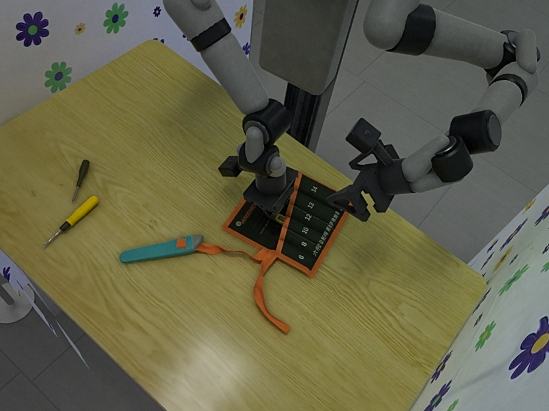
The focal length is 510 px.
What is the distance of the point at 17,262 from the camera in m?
0.927

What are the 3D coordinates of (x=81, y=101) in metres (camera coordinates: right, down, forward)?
(-0.431, -0.232, 1.144)

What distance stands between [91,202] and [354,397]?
61.0 cm

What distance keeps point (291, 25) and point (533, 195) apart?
1546mm

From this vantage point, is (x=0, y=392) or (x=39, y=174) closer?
(x=39, y=174)

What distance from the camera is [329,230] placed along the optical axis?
1015 mm

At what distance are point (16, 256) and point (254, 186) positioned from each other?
45.2 centimetres

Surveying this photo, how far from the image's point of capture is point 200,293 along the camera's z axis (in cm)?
93.4

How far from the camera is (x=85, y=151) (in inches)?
42.24

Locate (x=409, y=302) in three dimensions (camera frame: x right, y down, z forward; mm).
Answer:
(261, 188, 972)

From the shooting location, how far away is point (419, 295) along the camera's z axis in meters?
0.982

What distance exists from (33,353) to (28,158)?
779 mm

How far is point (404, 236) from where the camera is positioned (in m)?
1.050

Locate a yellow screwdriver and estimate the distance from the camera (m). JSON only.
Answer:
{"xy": [78, 214], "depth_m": 0.975}

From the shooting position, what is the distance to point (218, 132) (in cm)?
114.2

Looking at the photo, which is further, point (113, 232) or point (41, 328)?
point (41, 328)

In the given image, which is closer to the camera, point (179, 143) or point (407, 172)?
point (407, 172)

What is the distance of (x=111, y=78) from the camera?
1191mm
